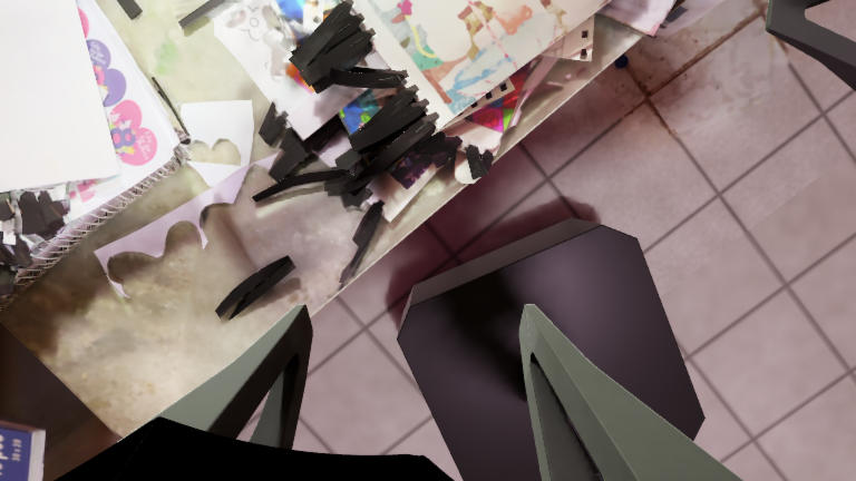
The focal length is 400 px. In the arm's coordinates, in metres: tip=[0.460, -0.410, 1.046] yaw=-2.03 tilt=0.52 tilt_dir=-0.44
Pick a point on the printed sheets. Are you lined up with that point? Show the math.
Printed sheets: at (115, 75)
Going straight down, the gripper lands at: (429, 202)
Offset right in the picture ≈ -0.233 m
Offset up in the picture ≈ 0.126 m
Picture right, in the arm's axes = (cos(yaw), sin(yaw)) = (cos(-2.03), sin(-2.03)) = (-0.443, -0.896)
Picture up, in the arm's axes = (-sin(yaw), cos(yaw)) = (0.896, -0.443)
Move = offset right · picture right + offset up · picture up = -0.233 · (-0.443, -0.896) + 0.126 · (0.896, -0.443) = (0.216, 0.153) m
New position = tip + move = (0.460, -0.410) + (0.216, 0.153) = (0.676, -0.257) m
Length of the move = √(0.216² + 0.153²) = 0.265 m
Lined up (within 0.02 m)? 0.265 ≥ 0.02, so no
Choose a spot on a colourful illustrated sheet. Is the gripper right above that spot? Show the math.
Colourful illustrated sheet: at (437, 33)
Going straight down, the gripper lands at: (429, 202)
Offset right in the picture ≈ 0.010 m
Offset up in the picture ≈ 0.158 m
Picture right, in the arm's axes = (cos(yaw), sin(yaw)) = (cos(-2.03), sin(-2.03)) = (-0.443, -0.896)
Picture up, in the arm's axes = (-sin(yaw), cos(yaw)) = (0.896, -0.443)
Move = offset right · picture right + offset up · picture up = 0.010 · (-0.443, -0.896) + 0.158 · (0.896, -0.443) = (0.137, -0.079) m
New position = tip + move = (0.460, -0.410) + (0.137, -0.079) = (0.597, -0.489) m
Length of the move = √(0.137² + (-0.079)²) = 0.158 m
Lined up (within 0.02 m)? 0.158 ≥ 0.02, so no
